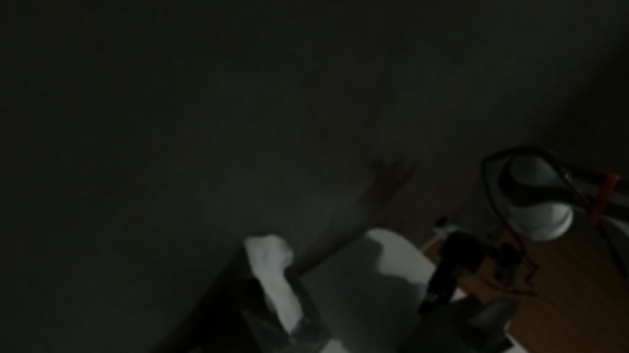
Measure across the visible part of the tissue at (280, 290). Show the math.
Real size ≈ 12.3 cm
Edge pixels: (265, 237), (292, 328)
Size in the image = sqrt((292 - 265)^2 + (328 - 237)^2) = 95 px
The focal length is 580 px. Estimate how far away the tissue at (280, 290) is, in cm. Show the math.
Distance = focal length * real size / size in the image = 580 * 12.3 / 95 = 75.1 cm
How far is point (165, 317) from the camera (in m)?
0.664
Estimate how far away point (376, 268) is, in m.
1.104
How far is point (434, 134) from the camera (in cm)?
104.2
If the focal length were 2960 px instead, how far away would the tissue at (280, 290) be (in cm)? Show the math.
Distance = focal length * real size / size in the image = 2960 * 12.3 / 95 = 383.2 cm
